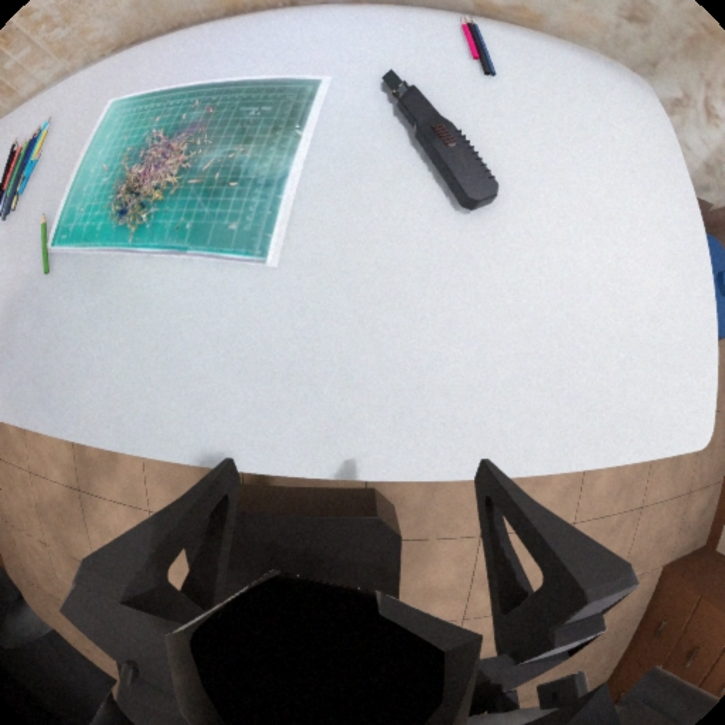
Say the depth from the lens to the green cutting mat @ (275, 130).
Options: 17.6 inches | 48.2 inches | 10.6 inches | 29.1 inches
10.6 inches
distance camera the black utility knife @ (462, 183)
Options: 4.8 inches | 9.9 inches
9.9 inches
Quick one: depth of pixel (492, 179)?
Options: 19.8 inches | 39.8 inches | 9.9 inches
9.9 inches
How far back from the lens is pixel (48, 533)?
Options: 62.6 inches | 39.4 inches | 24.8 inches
39.4 inches
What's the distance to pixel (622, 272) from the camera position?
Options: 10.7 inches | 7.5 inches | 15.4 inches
10.7 inches
